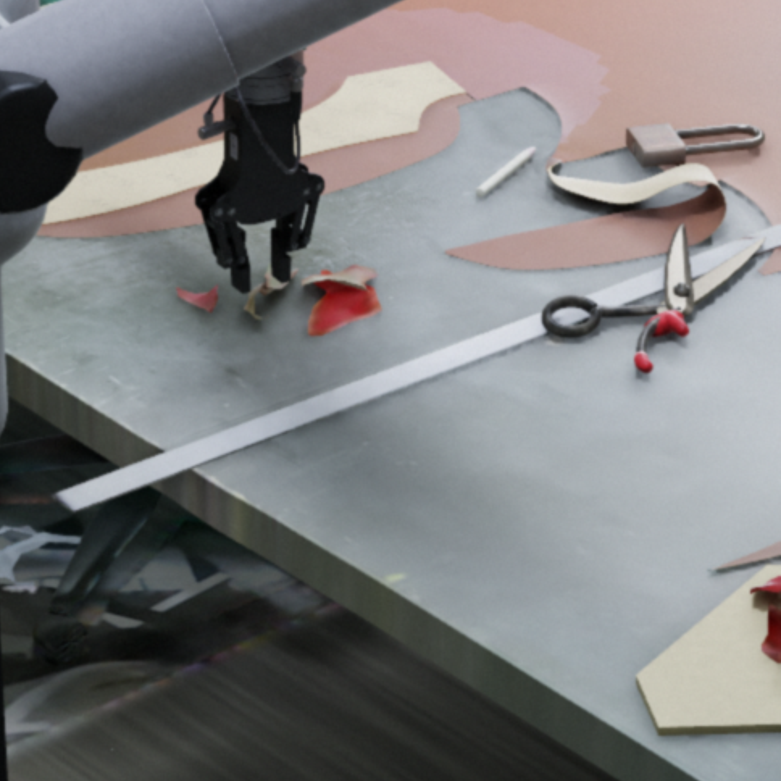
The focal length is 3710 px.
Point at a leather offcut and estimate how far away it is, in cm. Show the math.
Pixel: (325, 318)
Endpoints: (313, 308), (382, 308)
Apparent size = 382 - 313 = 69 px
Physical size ≈ 5.1 cm
Distance = focal length * physical size / apparent size = 3710 * 5.1 / 69 = 274.2 cm
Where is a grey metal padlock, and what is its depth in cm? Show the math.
Pixel: (651, 146)
Endpoints: (627, 148), (764, 134)
Apparent size = sqrt((764 - 627)^2 + (148 - 134)^2) = 138 px
Physical size ≈ 10.7 cm
Distance = focal length * physical size / apparent size = 3710 * 10.7 / 138 = 287.7 cm
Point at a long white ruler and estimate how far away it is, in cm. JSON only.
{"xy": [286, 423], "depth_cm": 250.6}
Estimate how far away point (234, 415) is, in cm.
252.2
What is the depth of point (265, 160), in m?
2.552
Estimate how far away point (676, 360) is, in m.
2.586
